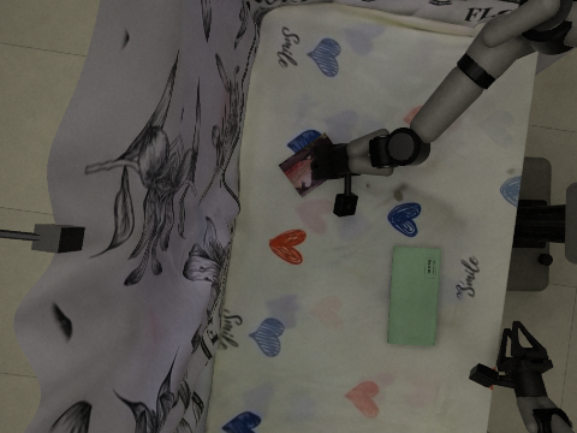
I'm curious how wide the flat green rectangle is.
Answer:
The flat green rectangle is approximately 4.2 in in width.
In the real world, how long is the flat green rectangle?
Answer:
Physically, the flat green rectangle is about 8.4 in in length.
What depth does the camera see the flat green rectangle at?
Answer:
From the lens, the flat green rectangle is about 40.5 in away.
